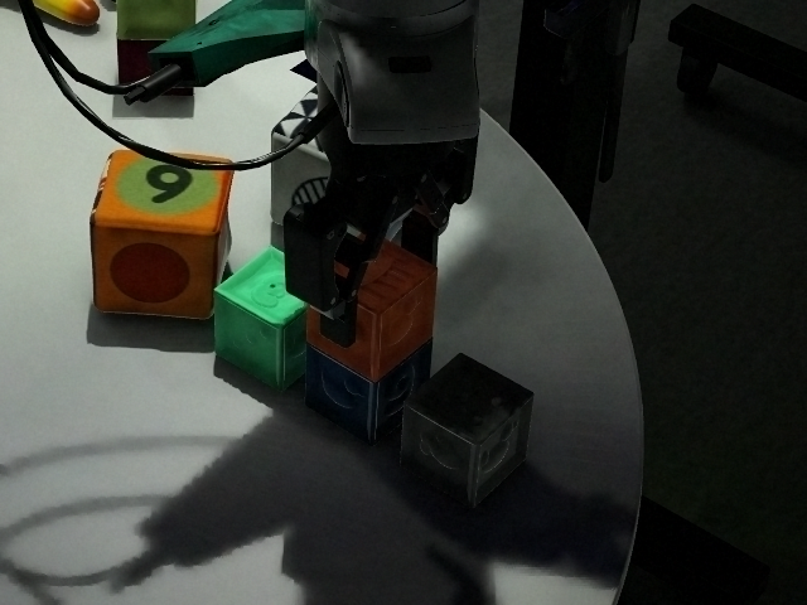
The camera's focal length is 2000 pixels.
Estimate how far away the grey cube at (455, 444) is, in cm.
116.0
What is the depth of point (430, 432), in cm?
114.1
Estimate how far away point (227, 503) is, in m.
1.14
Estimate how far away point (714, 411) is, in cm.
228.7
